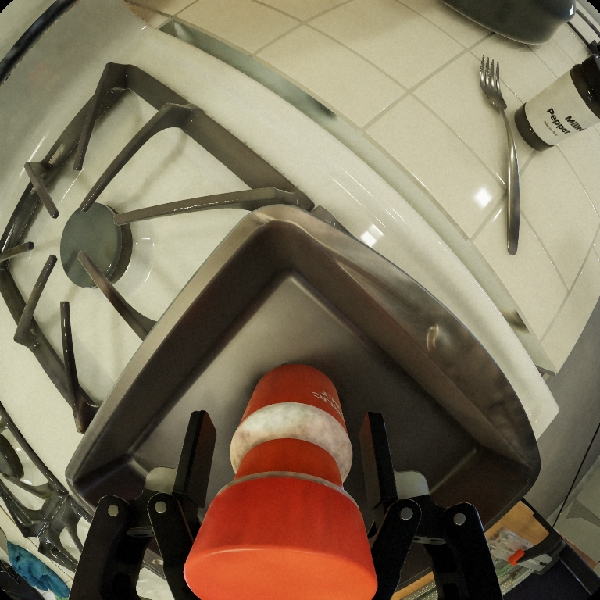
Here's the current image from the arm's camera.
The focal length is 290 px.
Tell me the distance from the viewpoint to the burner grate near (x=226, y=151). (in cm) 16.8 centimeters
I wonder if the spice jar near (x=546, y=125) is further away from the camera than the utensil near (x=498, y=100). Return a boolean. false
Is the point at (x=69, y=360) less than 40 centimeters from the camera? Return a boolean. true
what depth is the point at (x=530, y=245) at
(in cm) 17.2 centimeters
